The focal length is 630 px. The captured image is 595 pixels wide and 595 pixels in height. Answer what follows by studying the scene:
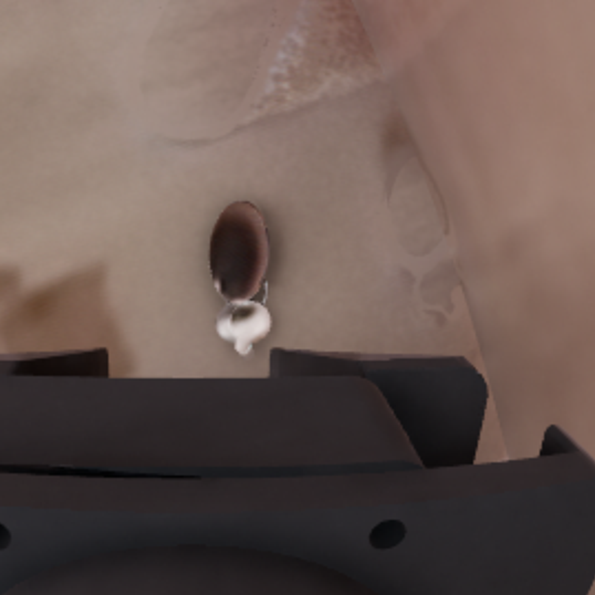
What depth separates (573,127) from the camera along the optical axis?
23.3 centimetres

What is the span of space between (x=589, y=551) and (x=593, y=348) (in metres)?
0.220

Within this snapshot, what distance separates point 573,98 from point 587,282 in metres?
0.078

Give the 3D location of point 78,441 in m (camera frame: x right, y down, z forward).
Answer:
(-0.026, 0.018, 0.071)

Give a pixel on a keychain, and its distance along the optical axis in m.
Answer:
[237,266], 0.309 m

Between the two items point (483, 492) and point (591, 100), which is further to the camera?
point (591, 100)

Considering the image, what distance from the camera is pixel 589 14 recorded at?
0.201 m

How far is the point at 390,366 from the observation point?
0.090 m

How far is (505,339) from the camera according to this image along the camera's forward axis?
332mm

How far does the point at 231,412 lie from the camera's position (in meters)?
0.078

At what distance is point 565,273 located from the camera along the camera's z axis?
0.270 m

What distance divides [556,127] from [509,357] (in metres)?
0.136

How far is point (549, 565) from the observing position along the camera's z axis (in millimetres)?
68

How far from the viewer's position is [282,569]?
58 mm

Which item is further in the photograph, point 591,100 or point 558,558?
point 591,100

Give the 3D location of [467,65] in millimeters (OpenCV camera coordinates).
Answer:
(84, -108, 280)
